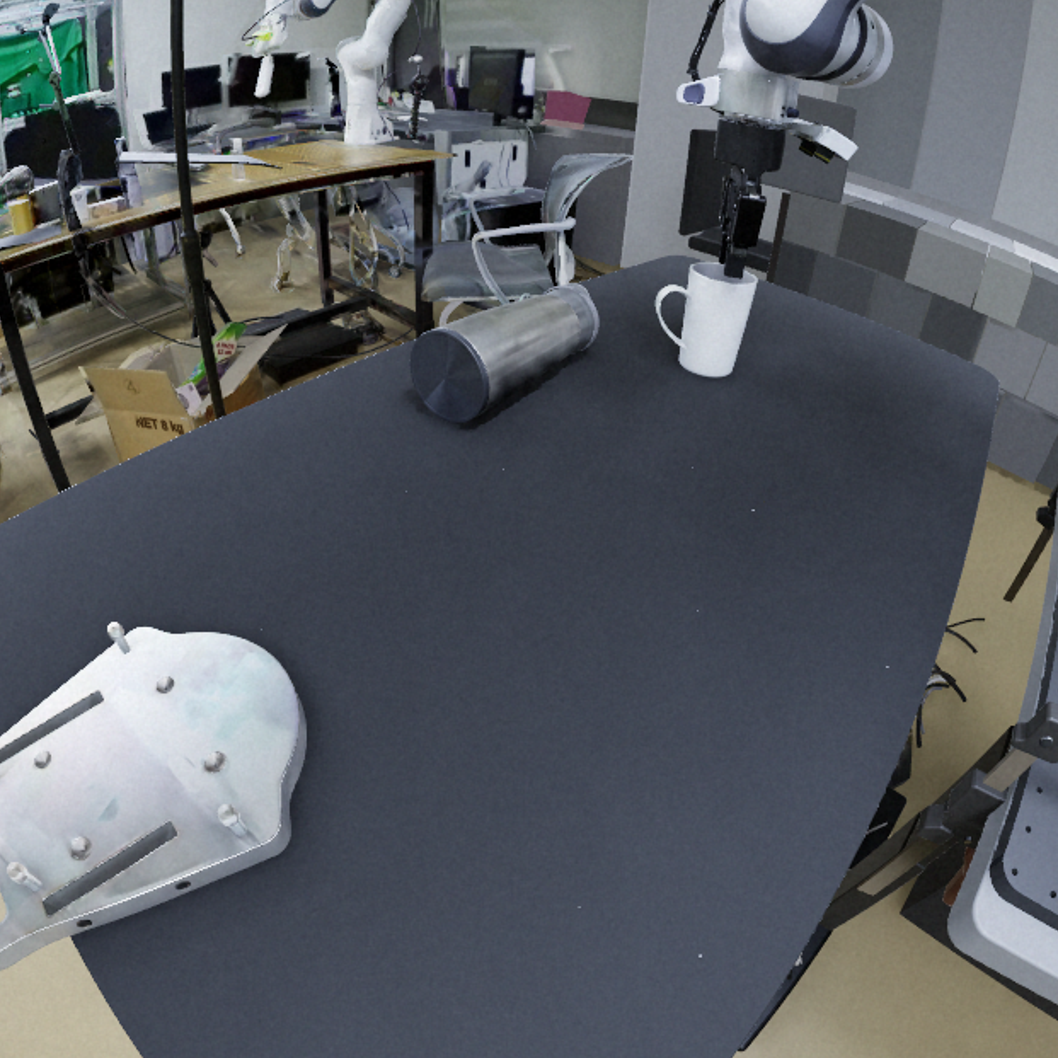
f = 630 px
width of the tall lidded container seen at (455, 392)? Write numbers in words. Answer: ninety-one millimetres
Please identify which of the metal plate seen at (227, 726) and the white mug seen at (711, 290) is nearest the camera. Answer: the metal plate
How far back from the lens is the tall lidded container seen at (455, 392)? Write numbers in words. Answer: six hundred nine millimetres
